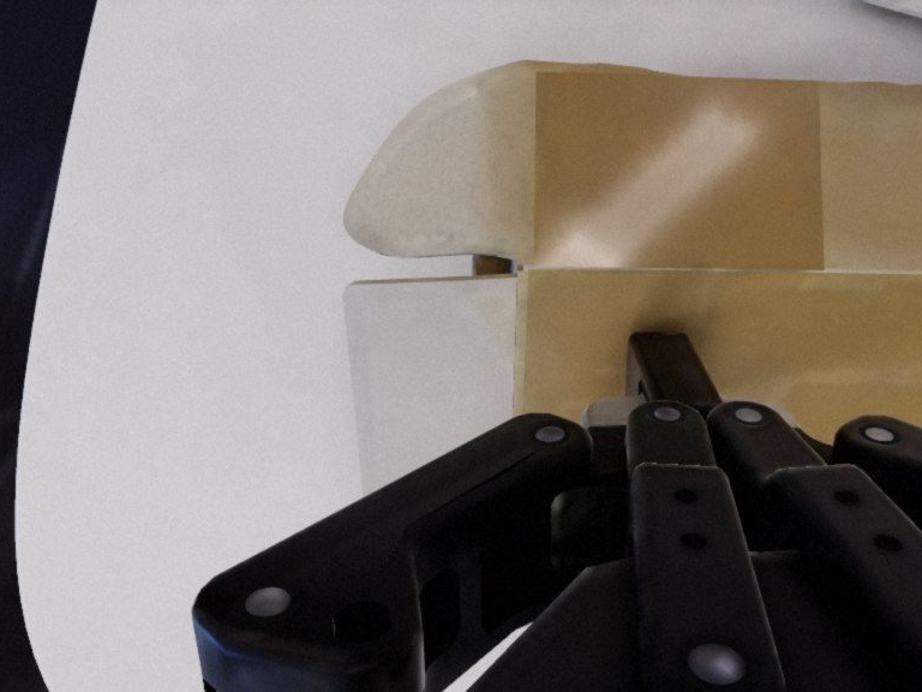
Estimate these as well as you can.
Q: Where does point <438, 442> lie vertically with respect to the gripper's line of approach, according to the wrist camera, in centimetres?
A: down by 2.1 centimetres
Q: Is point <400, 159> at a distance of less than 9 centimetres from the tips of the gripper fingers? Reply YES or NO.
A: YES
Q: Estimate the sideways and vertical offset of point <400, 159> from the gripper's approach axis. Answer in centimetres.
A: left by 5.2 centimetres; up by 4.2 centimetres
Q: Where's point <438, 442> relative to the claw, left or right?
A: left
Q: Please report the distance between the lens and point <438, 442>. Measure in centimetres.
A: 19.0 centimetres
